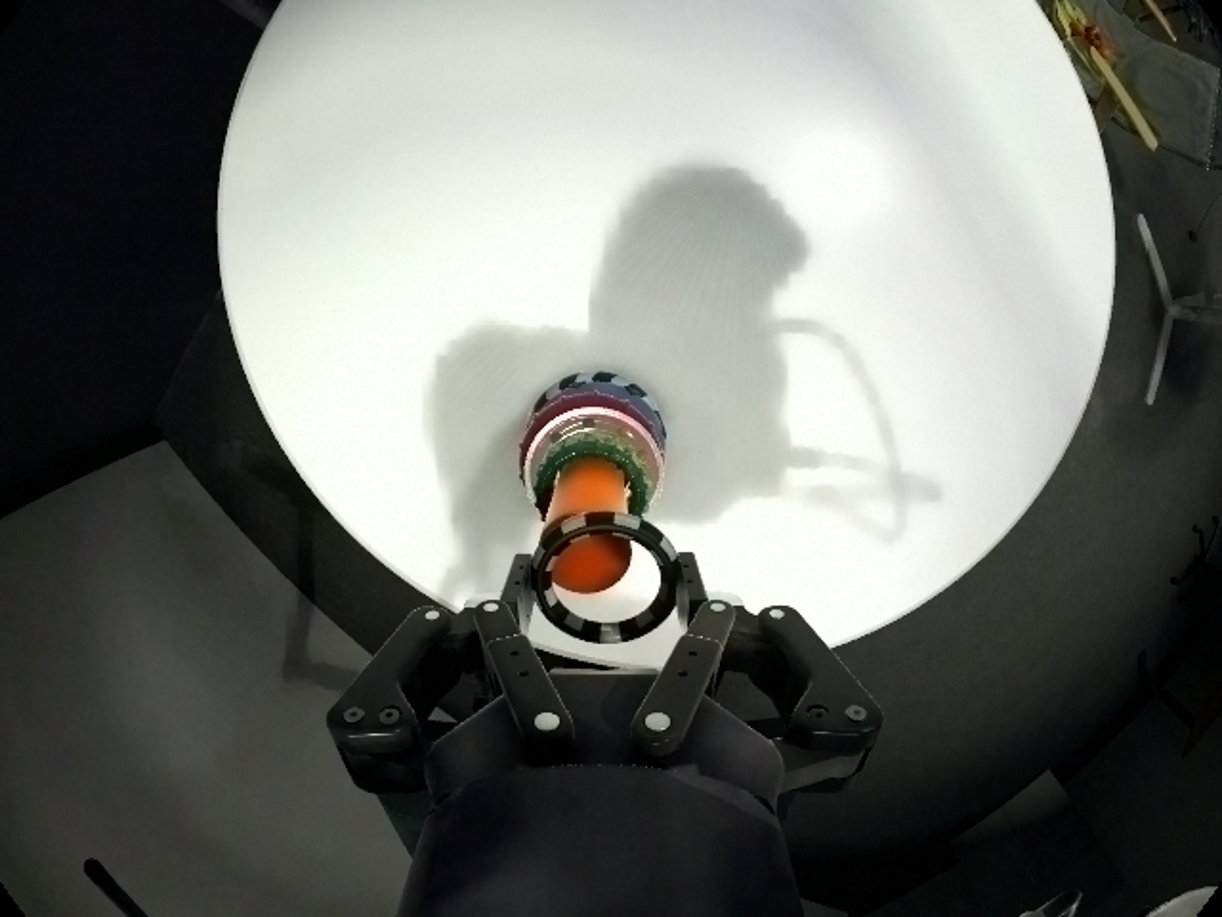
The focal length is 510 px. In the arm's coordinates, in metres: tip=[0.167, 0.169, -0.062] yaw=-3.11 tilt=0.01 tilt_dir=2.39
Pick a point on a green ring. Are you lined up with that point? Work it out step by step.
Green ring: pixel (541, 501)
Going straight down, the gripper lands at: (606, 559)
Offset right in the picture ~ -0.036 m
Offset up in the picture ~ -0.002 m
Picture right, in the arm's axes = (cos(yaw), sin(yaw)) = (cos(-3.11), sin(-3.11)) = (-1.000, -0.032)
Picture up, in the arm's axes = (-sin(yaw), cos(yaw)) = (0.032, -1.000)
Move = offset right * picture right + offset up * picture up = -0.036 * (-1.000, -0.032) + (-0.002) * (0.032, -1.000) = (0.036, 0.003) m
Goal = tip + move = (0.167, 0.169) + (0.036, 0.003) = (0.203, 0.172) m
Distance to move = sqrt(0.036**2 + 0.003**2) = 0.036 m
Lined up (within 0.02 m)? 0.036 >= 0.02, so no
